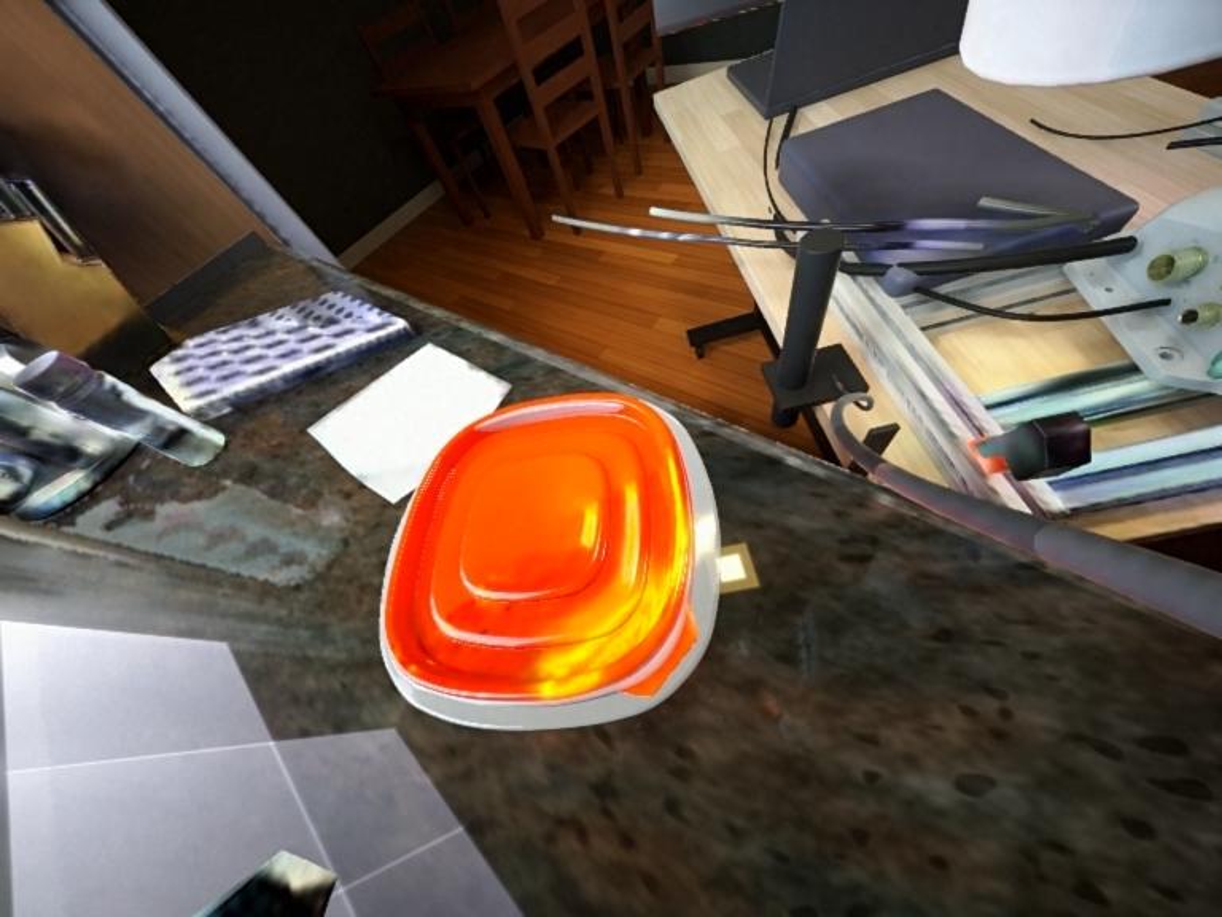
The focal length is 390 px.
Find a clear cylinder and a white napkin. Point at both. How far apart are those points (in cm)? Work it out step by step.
Clear cylinder: pixel (201, 441), depth ≈ 43.7 cm
White napkin: pixel (436, 384), depth ≈ 41.2 cm
Offset across the image ≈ 28.3 cm
Depth offset = 43.7 − 41.2 = 2.5 cm
Straight-line distance = √(offset across the image² + depth offset²) = √(28.3² + 2.5²) = 28.4 cm
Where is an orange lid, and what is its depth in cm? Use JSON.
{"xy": [552, 510], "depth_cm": 19.3}
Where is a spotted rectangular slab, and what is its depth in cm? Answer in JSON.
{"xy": [221, 362], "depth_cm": 51.6}
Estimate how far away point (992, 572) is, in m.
0.213
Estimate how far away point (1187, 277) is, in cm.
29.8
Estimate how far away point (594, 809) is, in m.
0.204
